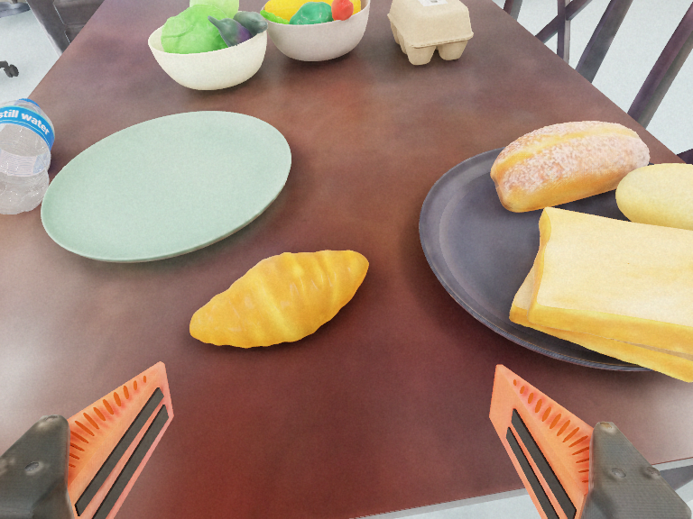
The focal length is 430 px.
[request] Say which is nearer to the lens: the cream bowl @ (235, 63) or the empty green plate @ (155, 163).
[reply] The empty green plate.
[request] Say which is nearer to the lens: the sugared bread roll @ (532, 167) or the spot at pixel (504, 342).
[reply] The spot at pixel (504, 342).
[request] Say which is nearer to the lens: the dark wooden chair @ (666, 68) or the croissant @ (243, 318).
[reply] The croissant.
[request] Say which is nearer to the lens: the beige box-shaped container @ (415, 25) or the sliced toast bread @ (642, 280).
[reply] The sliced toast bread.
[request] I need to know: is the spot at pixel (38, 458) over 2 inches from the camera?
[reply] Yep.
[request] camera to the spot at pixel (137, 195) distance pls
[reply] 0.473 meters.
